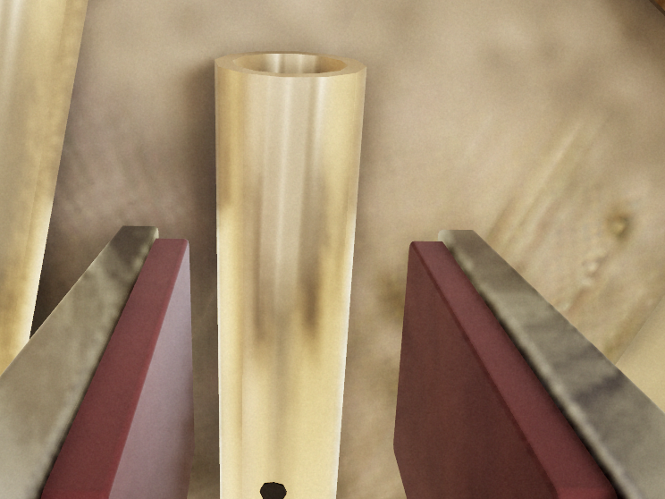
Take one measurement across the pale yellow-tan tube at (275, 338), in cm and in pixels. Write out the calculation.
Actual span ≈ 1.5 cm
Edges: (218, 338), (347, 338)
Apparent span = 347 − 218 = 129 px
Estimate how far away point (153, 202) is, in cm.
8.9
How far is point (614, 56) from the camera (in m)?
0.094
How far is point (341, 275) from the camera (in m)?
0.084
